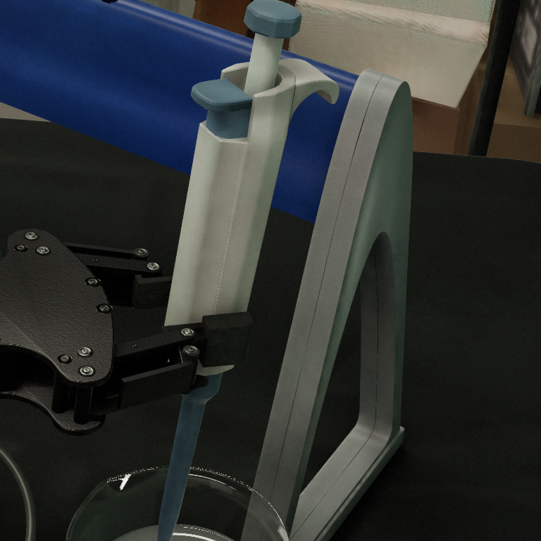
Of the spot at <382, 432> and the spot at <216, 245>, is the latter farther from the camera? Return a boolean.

false

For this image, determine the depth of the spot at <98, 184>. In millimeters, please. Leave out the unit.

1022

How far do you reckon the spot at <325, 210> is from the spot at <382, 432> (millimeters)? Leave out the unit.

214

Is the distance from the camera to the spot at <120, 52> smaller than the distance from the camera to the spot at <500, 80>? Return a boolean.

true

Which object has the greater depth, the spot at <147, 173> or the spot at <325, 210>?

spot at <147, 173>

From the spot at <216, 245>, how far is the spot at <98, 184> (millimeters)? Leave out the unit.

528

